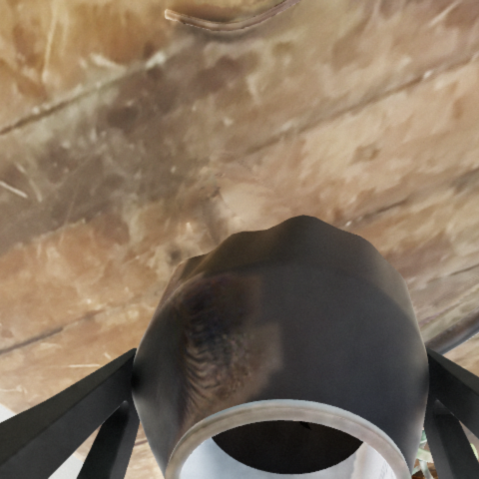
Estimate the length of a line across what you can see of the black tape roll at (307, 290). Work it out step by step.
Real size ≈ 6.9 cm
Edge pixels: (137, 346), (424, 346)
Apparent size = 424 - 137 = 287 px
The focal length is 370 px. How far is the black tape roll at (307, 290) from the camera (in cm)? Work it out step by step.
Distance = focal length * real size / apparent size = 370 * 6.9 / 287 = 8.9 cm
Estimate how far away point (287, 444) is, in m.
0.12
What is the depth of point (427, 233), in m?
0.15
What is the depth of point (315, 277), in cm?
8.4
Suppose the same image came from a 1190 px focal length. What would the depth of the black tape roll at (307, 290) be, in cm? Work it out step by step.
Distance = focal length * real size / apparent size = 1190 * 6.9 / 287 = 28.6 cm
